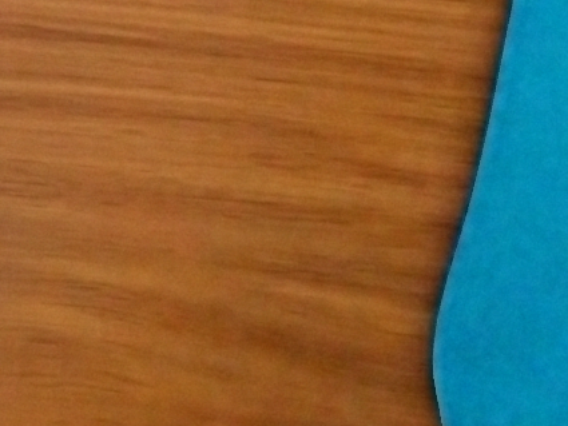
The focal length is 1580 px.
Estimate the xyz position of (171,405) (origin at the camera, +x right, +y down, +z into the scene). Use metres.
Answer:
(-0.020, 0.035, 0.291)

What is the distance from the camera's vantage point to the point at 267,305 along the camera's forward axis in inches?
11.20

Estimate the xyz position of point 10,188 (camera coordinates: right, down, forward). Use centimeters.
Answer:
(-4.8, -0.4, 28.1)

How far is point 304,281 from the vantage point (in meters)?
0.283

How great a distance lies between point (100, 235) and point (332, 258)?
0.041 m

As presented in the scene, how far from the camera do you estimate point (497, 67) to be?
27.0cm

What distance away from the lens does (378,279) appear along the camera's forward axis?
28.2 cm

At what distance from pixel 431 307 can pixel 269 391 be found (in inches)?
1.32

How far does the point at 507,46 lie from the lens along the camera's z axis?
0.263 metres

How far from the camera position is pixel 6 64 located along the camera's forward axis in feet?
0.902

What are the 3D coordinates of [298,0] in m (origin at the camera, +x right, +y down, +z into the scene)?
(0.003, -0.036, 0.269)

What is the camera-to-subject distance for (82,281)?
0.285m

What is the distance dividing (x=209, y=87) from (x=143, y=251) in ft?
0.106

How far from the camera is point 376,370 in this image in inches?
11.29

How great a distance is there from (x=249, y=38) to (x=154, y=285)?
4.8cm

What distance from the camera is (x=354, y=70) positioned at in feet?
0.890
